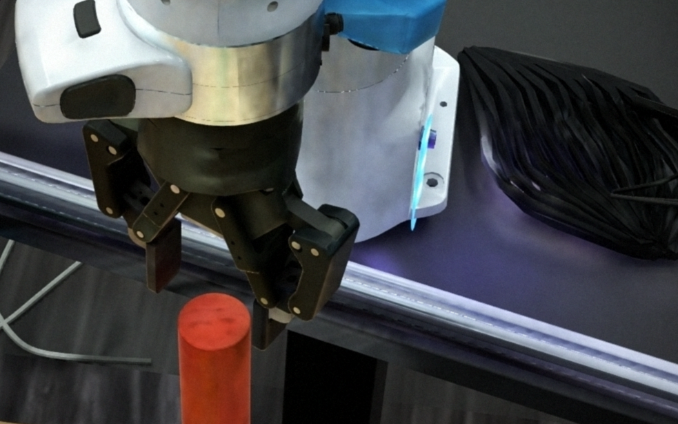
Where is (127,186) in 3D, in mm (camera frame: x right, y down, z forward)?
(-105, -13, 908)

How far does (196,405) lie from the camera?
973 millimetres

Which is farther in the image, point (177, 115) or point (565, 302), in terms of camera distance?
point (565, 302)

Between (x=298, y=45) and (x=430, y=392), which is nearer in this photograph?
(x=298, y=45)

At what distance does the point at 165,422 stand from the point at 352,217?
1470mm

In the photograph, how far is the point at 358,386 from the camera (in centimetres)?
155.4

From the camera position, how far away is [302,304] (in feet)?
2.836

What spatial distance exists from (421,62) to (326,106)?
11.4cm

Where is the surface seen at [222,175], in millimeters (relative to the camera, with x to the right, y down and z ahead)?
(-51, -16, 806)

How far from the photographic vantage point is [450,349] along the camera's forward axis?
1.268 metres

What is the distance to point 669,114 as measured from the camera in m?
1.345

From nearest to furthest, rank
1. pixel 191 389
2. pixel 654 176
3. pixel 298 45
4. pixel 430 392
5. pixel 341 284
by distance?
pixel 298 45, pixel 191 389, pixel 341 284, pixel 654 176, pixel 430 392

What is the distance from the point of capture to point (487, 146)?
53.63 inches

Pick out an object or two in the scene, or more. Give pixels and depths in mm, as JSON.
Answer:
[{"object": "red cylinder", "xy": [223, 359], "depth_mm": 940}]

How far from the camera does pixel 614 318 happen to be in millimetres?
1295

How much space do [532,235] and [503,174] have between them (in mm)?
49

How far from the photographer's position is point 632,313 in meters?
1.299

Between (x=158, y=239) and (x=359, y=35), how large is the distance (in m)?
0.159
